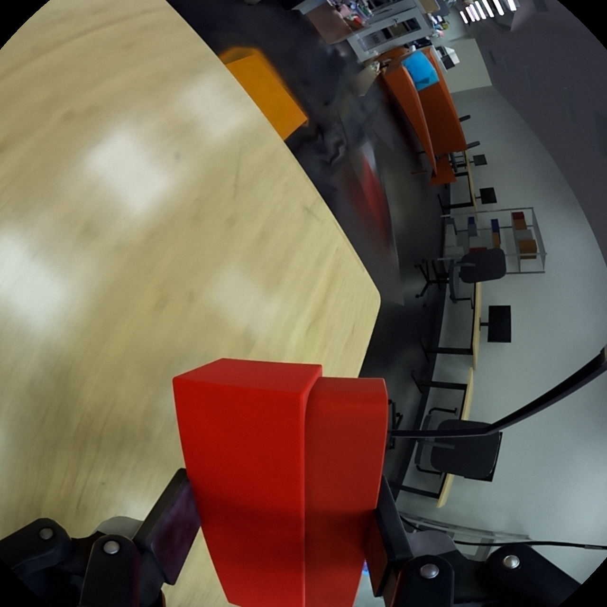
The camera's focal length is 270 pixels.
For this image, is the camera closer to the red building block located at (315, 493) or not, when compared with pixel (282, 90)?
Yes
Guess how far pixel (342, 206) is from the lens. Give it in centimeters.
183.0 centimeters
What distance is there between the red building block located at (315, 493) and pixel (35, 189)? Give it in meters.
0.210 meters
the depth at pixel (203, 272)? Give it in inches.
7.9 inches
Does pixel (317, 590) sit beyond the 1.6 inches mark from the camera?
Yes
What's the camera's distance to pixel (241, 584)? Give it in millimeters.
69 millimeters
